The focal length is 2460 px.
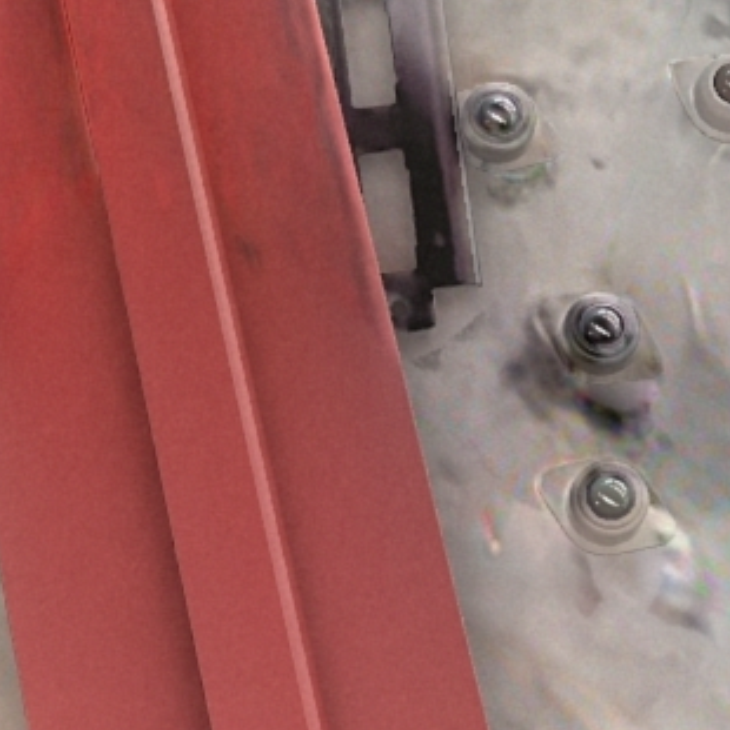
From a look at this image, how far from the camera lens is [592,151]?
82.0 cm

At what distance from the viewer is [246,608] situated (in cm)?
72.4

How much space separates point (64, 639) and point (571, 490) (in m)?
0.16

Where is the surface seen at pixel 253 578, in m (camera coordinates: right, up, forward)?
(-0.033, -0.062, 0.727)

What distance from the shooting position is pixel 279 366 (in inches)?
29.78

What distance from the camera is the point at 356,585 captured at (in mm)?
737

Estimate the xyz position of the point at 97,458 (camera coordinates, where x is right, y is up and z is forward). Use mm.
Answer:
(-80, -28, 748)

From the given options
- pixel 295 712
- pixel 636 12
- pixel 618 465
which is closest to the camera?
pixel 295 712

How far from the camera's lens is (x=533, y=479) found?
0.79 m

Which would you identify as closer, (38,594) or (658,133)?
(38,594)

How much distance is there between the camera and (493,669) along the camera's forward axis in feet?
2.53

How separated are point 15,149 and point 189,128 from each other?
0.06 m

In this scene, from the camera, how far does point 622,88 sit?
82.7 cm

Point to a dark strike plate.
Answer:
(429, 123)

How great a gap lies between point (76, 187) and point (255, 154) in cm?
5.7

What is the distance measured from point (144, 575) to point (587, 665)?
14.2 cm

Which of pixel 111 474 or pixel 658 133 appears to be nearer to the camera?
pixel 111 474

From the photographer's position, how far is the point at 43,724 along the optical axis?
2.379 ft
